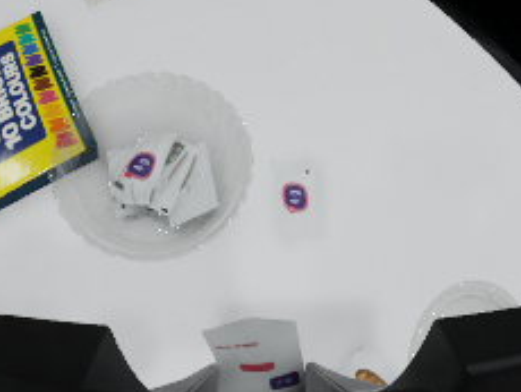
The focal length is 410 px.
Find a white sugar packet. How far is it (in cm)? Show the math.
Location: (186, 157)
Opposite edges: (158, 212), (189, 142)
Size in pixels = sqrt((189 - 158)^2 + (212 - 142)^2) = 77 px
True size: about 5.3 cm
Distance = focal length * true size / size in pixels = 410 * 5.3 / 77 = 28.2 cm
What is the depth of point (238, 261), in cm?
27.8
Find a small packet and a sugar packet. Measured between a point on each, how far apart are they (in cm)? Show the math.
Small packet: at (293, 205), depth: about 29.7 cm
Sugar packet: at (137, 191), depth: about 26.6 cm
Difference in the image plane: about 10.7 cm
Depth difference = 29.7 - 26.6 = 3.1 cm
Total distance = sqrt(difference in the image plane^2 + depth difference^2) = sqrt(10.7^2 + 3.1^2) = 11.1 cm
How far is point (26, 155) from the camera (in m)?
0.265
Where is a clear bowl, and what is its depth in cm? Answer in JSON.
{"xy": [107, 109], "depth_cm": 26.5}
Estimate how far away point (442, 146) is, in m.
0.341
